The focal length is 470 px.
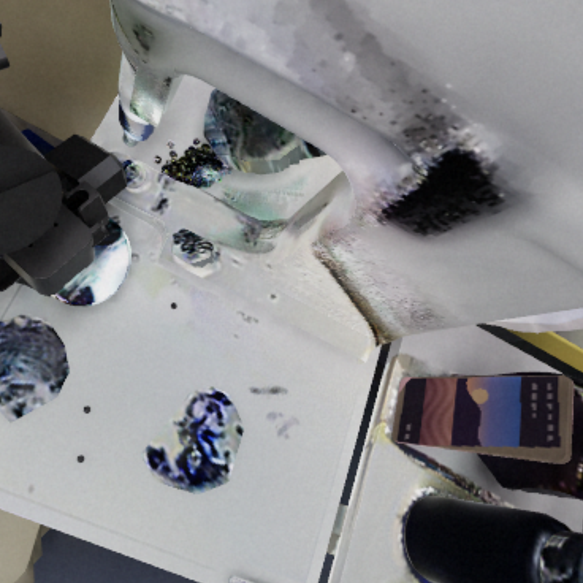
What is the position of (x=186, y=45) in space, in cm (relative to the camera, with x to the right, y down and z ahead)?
(-5.8, -13.1, 24.7)

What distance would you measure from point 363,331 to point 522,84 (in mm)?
334

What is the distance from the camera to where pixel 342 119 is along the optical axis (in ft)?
0.904

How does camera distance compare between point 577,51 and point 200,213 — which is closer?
point 577,51

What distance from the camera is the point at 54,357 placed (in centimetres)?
39.8

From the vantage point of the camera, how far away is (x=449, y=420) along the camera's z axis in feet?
1.613

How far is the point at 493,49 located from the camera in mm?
205

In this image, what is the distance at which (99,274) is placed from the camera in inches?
16.44

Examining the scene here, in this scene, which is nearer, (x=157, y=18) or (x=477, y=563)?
(x=157, y=18)

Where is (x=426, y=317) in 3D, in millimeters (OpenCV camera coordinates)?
(116, 24, 455)

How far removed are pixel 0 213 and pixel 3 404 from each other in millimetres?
241

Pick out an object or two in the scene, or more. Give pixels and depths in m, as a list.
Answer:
- black flask [509,560]: 0.405 m

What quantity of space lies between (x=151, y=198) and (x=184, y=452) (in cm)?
24.7

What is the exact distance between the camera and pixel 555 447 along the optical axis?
41.6 cm

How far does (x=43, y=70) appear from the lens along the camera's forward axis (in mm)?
739

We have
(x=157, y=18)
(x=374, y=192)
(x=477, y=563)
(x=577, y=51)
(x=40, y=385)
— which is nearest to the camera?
(x=577, y=51)

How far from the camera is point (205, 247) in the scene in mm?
450

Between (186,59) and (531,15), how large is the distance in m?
0.163
